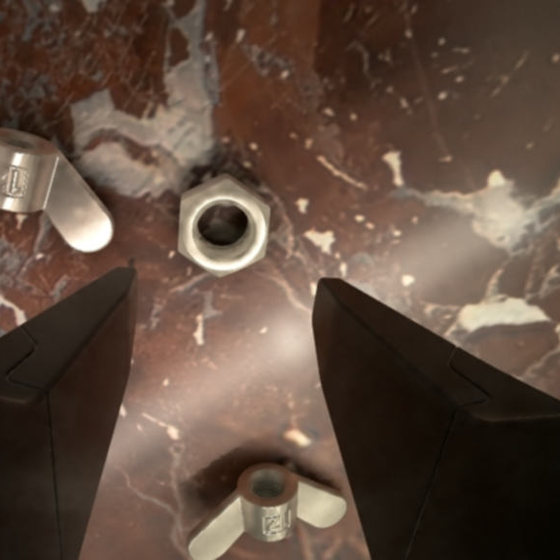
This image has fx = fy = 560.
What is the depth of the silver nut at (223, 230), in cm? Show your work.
True size ~ 2.7 cm
Edge pixels: (221, 277), (227, 173)
Size in the image = sqrt((227 - 221)**2 + (277 - 173)**2) = 104 px
Distance = focal length * true size / size in the image = 560 * 2.7 / 104 = 14.5 cm
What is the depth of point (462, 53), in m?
0.145
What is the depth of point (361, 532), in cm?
19.8
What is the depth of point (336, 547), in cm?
20.0
